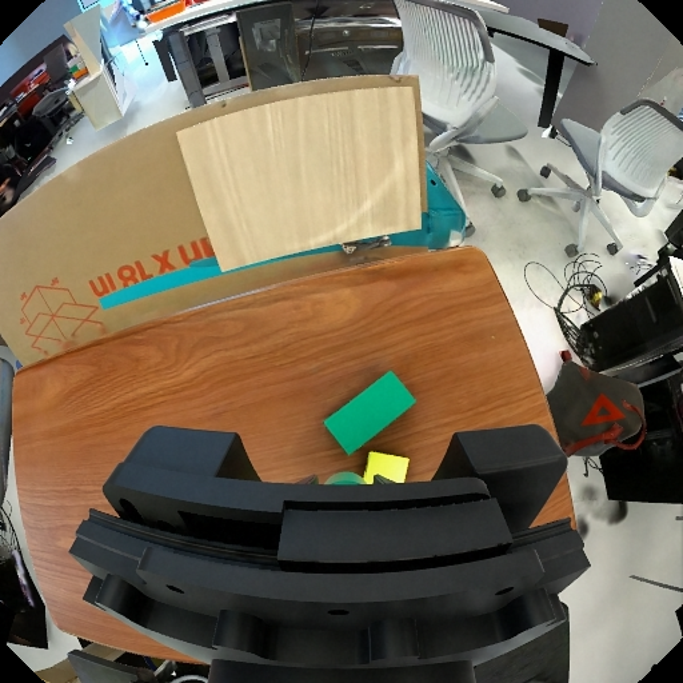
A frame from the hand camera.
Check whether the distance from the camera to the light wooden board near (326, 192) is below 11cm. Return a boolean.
false
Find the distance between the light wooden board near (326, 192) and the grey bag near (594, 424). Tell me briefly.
Best guess: 93.7cm.
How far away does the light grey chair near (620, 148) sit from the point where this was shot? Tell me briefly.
Approximately 67.3cm.
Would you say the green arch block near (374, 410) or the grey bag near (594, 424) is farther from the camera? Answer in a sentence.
That would be the grey bag.
